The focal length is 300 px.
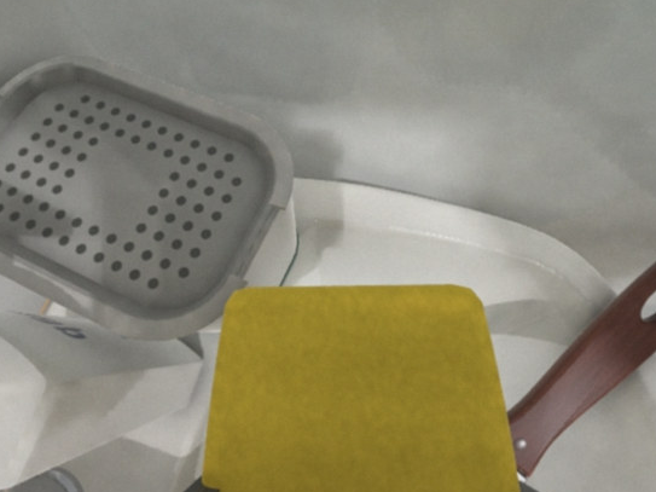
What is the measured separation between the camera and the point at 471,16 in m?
0.115

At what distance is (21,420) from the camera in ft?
0.234

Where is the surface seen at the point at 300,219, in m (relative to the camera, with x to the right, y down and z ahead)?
(-0.021, -0.018, 0.211)

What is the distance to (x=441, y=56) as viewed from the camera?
0.131 metres

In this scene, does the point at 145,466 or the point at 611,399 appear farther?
the point at 611,399

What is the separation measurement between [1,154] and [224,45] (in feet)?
0.364

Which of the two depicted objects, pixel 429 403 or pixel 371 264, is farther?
pixel 371 264

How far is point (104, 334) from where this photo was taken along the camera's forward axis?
120 mm

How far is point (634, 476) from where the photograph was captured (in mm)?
188

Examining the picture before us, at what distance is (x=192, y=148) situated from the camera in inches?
5.07

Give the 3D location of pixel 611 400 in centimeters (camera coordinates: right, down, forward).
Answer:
(17.9, 9.9, 19.8)

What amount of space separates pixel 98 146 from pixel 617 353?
0.951ft

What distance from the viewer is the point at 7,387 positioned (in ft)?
0.237

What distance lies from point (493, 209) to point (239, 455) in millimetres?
222

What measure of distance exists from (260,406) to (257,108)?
0.178 metres

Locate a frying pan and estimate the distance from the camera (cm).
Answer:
(591, 378), 18.3 cm

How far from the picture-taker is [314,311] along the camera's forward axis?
7.1 cm

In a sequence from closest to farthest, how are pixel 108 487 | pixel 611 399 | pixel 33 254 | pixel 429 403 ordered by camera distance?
pixel 429 403 < pixel 33 254 < pixel 108 487 < pixel 611 399
